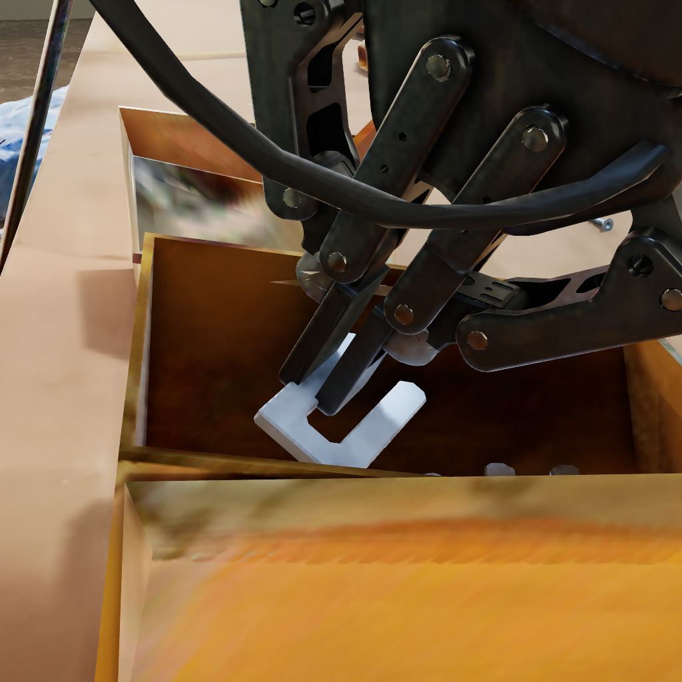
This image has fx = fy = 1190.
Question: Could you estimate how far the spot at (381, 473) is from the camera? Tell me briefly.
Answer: The depth is 0.254 m.

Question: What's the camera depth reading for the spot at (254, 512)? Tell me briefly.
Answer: 0.246 m, roughly.

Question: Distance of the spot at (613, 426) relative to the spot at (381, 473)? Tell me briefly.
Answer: Somewhere around 0.146 m.

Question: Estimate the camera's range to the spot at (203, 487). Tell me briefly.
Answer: Its depth is about 0.249 m.

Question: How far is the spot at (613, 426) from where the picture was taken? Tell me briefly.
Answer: I'd estimate 0.378 m.

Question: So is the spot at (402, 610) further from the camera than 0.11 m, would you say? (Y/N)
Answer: Y

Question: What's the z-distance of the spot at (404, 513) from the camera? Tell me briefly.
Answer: About 0.245 m.

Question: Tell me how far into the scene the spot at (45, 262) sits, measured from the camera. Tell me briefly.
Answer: I'd say 0.565 m.

